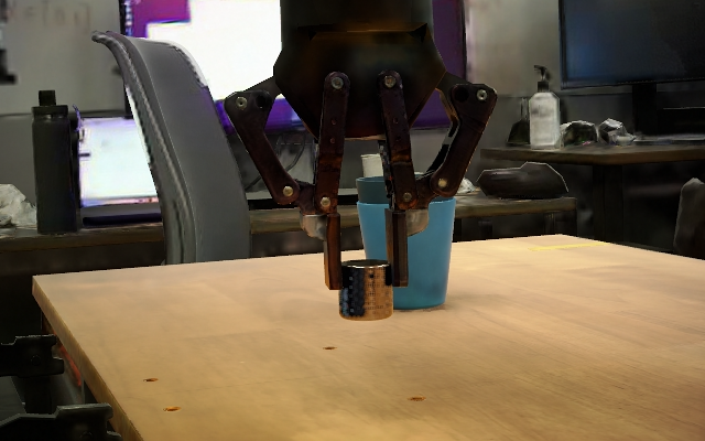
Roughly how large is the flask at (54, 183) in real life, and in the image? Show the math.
Physical size ≈ 26.8 cm
Edge pixels: (49, 90), (57, 234)
Size in the image = √((57 - 49)² + (234 - 90)²) = 144 px
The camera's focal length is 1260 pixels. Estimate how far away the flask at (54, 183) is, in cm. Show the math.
Depth = focal length · physical size / size in the image = 1260 · 26.8 / 144 = 234.5 cm
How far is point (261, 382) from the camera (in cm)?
73.7
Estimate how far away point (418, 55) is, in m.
0.61
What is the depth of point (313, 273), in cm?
120.0
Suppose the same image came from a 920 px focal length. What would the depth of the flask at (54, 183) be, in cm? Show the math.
Depth = focal length · physical size / size in the image = 920 · 26.8 / 144 = 171.2 cm
